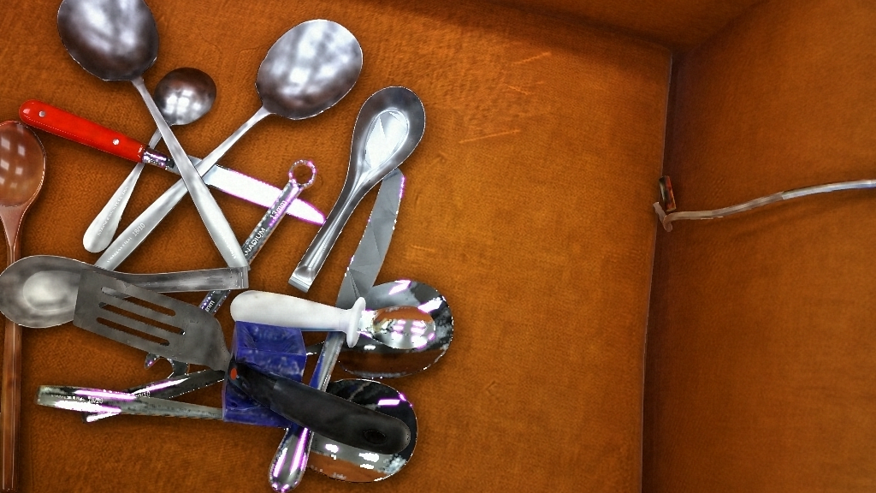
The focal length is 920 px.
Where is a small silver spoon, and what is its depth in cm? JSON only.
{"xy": [180, 89], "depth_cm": 62.1}
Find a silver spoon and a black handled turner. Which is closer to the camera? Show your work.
Silver spoon: at (405, 121), depth: about 62.5 cm
Black handled turner: at (269, 370), depth: about 52.6 cm
Depths: 52.6 < 62.5
Answer: black handled turner
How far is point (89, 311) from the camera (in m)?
0.57
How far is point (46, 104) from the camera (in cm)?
60.2
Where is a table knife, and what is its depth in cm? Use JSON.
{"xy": [358, 271], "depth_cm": 59.2}
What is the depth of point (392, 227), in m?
0.60
